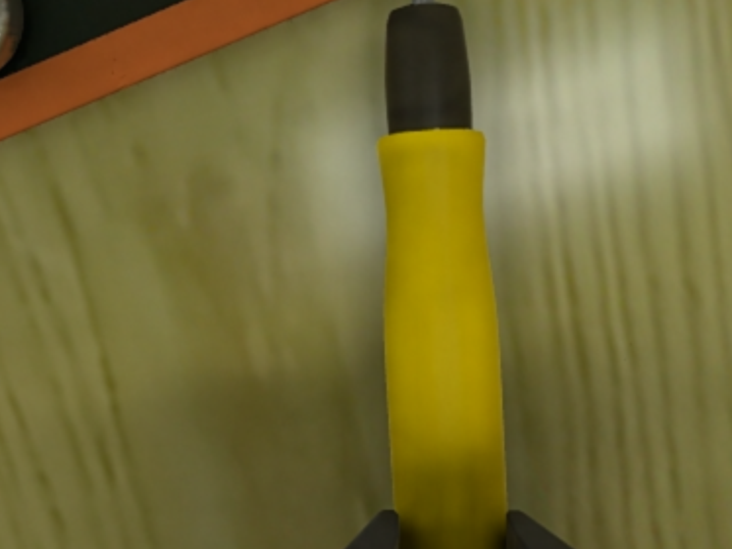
Please tell me whether point (230, 75) or the yellow screwdriver at (448, 379) is farther from the camera.
=> point (230, 75)
How far does the camera sit from point (627, 175)?
=> 17.7 cm
Where along the depth axis is point (471, 349), counting from the camera?
=> 13.1 cm
From the camera, how far is point (75, 195)?
=> 18.3 cm
How far from point (627, 175) is the yellow screwdriver at (448, 379)?
=> 6.9 cm
Where along the depth axis is point (530, 449), counting from the camera?
=> 18.6 cm
Could you estimate how far point (277, 161) is from the camera?
=> 18.0 cm
Estimate the camera's range to point (340, 195).
=> 18.0 cm
